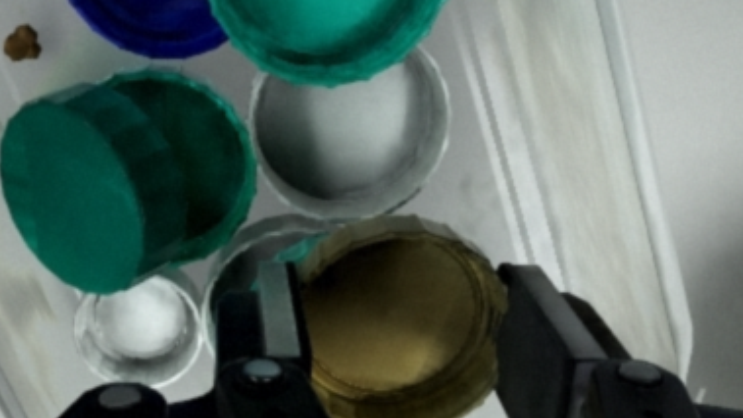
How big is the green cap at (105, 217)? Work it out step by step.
Physical size ≈ 3.8 cm
Edges: (52, 92), (135, 286)
Apparent size = sqrt((135 - 52)^2 + (286 - 92)^2) = 211 px
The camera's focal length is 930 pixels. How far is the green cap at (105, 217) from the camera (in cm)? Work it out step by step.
Depth = focal length * physical size / apparent size = 930 * 3.8 / 211 = 16.7 cm
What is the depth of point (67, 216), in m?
0.177
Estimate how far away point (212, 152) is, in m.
0.192
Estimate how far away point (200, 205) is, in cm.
19.7
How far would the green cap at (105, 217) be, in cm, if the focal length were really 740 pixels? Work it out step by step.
Depth = focal length * physical size / apparent size = 740 * 3.8 / 211 = 13.3 cm
